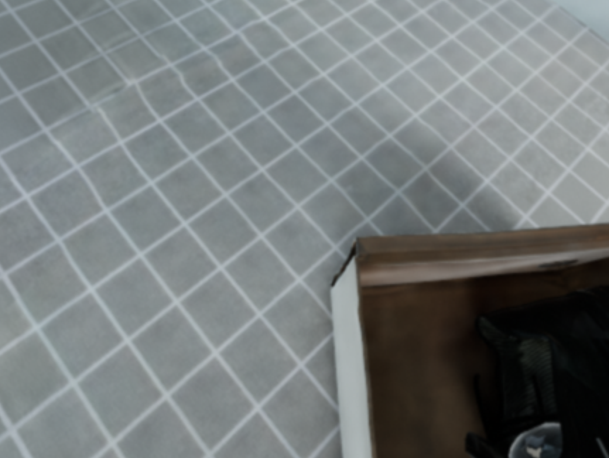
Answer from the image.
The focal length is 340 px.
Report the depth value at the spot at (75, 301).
0.270 meters
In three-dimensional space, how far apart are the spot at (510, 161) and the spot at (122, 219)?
0.351 meters
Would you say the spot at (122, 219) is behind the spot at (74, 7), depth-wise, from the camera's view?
no
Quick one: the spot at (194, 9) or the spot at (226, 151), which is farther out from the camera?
the spot at (194, 9)
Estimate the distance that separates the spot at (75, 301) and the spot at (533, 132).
0.430 meters
